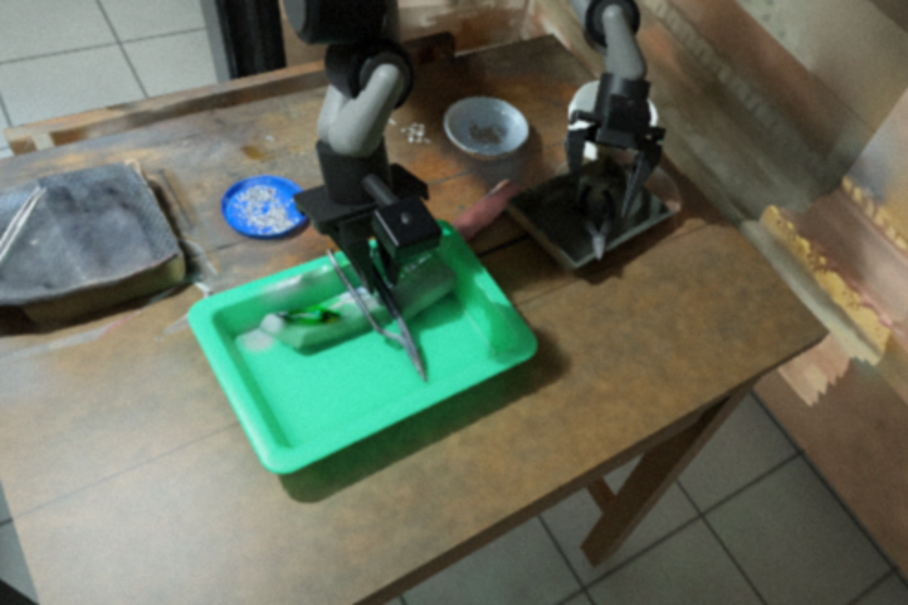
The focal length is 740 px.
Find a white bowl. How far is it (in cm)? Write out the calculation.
Pixel: (457, 110)
Endpoints: (443, 128), (527, 128)
Apparent size = 527 - 443 = 84 px
True size ~ 10.0 cm
Distance = focal length * true size / apparent size = 740 * 10.0 / 84 = 88.1 cm
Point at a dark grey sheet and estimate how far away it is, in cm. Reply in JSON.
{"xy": [76, 253], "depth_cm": 64.9}
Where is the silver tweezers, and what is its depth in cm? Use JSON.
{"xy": [2, 259], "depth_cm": 62.9}
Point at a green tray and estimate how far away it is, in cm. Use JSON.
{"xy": [307, 384], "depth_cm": 67.1}
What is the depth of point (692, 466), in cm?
166.5
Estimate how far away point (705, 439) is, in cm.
104.3
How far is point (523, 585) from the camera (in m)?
1.446
